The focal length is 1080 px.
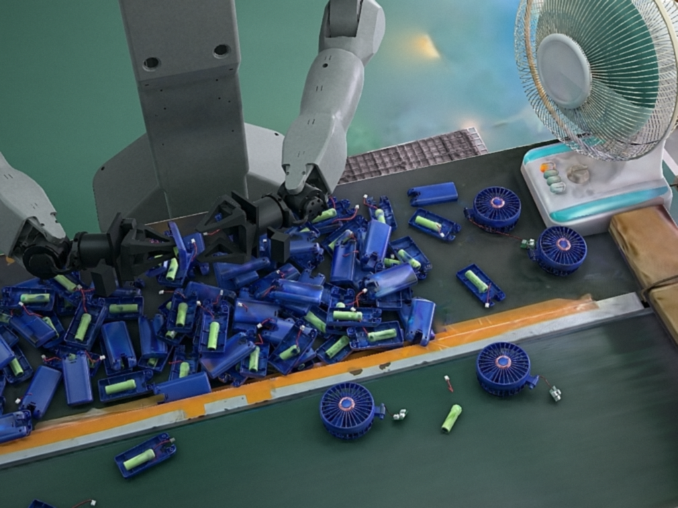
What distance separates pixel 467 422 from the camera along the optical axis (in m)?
1.733

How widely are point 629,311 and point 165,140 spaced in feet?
2.964

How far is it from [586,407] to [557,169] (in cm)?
49.1

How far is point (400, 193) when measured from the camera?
2.053 metres

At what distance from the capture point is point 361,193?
2.054 m

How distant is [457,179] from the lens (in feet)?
6.805

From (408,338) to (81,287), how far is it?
1.857 feet

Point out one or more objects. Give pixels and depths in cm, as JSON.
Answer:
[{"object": "blue casing", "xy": [175, 235], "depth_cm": 170.7}]

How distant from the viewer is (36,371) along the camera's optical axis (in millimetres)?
1817

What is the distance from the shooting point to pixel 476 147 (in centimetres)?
270.8

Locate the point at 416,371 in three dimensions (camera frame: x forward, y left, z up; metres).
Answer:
(1.796, -0.128, -0.196)

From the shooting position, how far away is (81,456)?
1706 millimetres

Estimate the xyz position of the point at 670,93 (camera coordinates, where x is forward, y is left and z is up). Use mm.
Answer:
(1840, -565, 274)

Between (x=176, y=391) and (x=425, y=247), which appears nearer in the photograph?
(x=176, y=391)

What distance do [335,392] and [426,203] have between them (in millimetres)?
460

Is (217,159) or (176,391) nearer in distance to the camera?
(176,391)

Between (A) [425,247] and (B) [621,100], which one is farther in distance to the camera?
(A) [425,247]

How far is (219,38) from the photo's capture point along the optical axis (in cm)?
181.0
